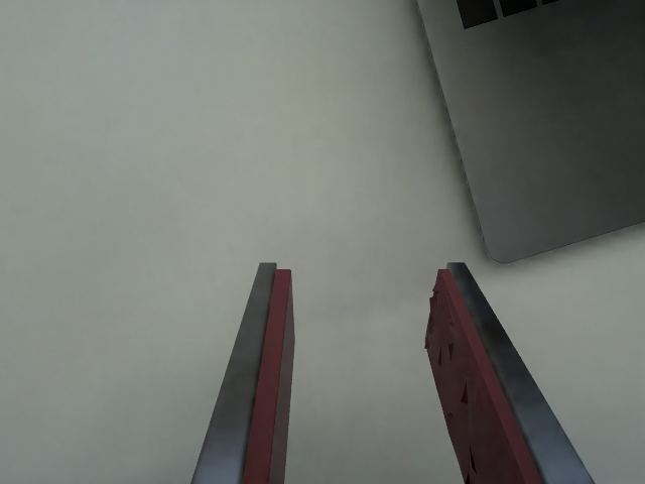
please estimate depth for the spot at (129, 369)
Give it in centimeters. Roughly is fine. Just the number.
20
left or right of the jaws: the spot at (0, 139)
left
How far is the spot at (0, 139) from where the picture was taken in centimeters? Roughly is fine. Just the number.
20
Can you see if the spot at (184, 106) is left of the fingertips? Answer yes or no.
Yes
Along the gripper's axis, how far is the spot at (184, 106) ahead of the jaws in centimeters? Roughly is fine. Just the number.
13
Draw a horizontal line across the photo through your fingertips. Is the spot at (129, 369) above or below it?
Below
